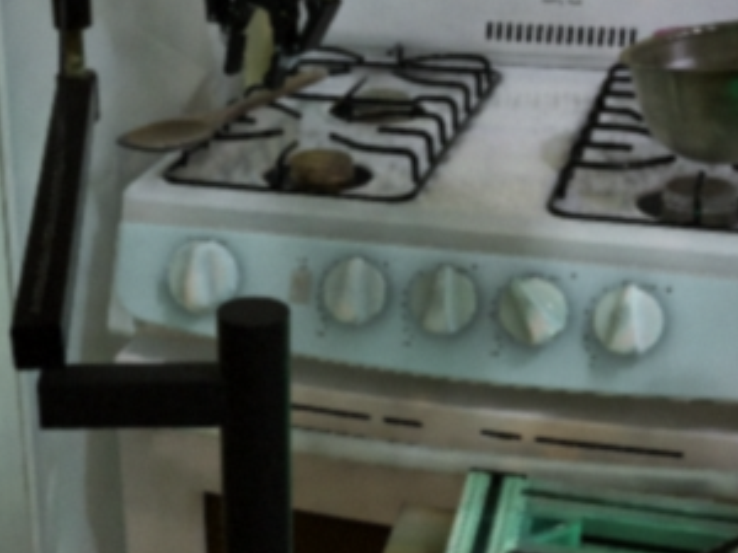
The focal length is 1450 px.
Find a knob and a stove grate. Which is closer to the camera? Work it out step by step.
Knob: pixel (436, 305), depth ≈ 113.1 cm
Stove grate: pixel (414, 168), depth ≈ 124.4 cm
Compare the depths: 113.1 < 124.4
Answer: knob
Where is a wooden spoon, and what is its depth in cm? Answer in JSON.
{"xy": [190, 129], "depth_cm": 130.4}
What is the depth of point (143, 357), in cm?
128.1
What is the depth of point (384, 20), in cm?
165.5
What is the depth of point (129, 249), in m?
1.257
